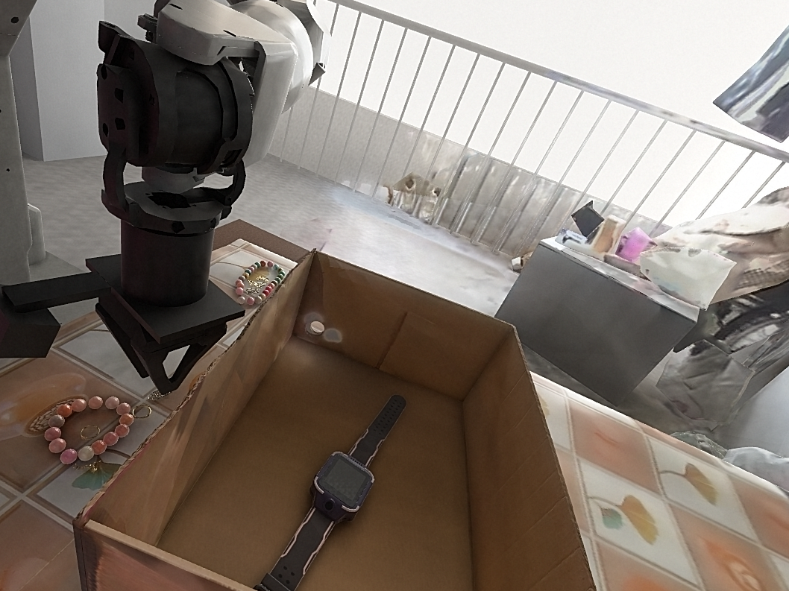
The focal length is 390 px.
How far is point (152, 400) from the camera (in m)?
0.340
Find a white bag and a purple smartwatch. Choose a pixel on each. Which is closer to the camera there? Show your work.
White bag: at (696, 282), depth ≈ 140.3 cm
Purple smartwatch: at (348, 477), depth ≈ 31.3 cm
Depths: 31.3 < 140.3
Answer: purple smartwatch
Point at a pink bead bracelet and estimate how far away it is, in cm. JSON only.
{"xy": [89, 453], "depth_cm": 27.8}
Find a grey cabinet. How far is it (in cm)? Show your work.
Position in the image: (605, 354)
Edge pixels: (564, 371), (624, 271)
Size in pixels = √((624 - 564)² + (371 - 271)²) = 117 px
Actual size ≈ 45.5 cm
Depth = focal length × actual size / size in pixels = 390 × 45.5 / 117 = 151.7 cm
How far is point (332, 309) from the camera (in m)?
0.437
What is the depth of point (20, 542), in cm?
23.3
